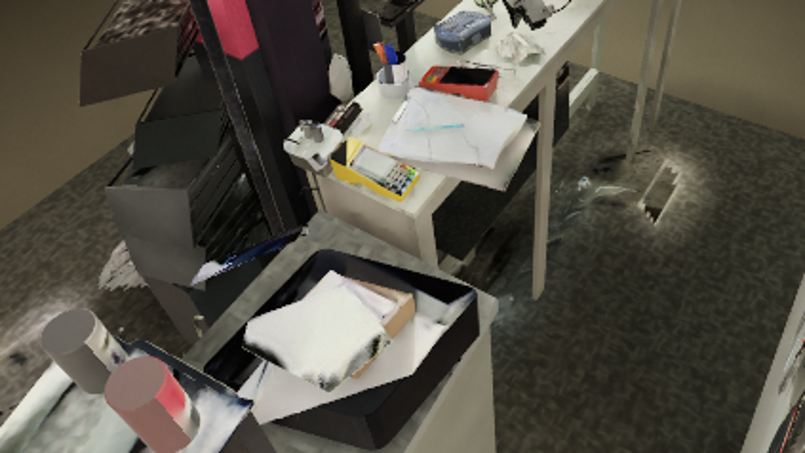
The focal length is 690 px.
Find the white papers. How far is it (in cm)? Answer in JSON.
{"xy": [436, 145], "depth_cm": 163.8}
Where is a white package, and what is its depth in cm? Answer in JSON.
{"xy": [354, 315], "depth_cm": 123.9}
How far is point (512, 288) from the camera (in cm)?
281.8
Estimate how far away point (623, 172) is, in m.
3.229
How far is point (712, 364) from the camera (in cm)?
255.0
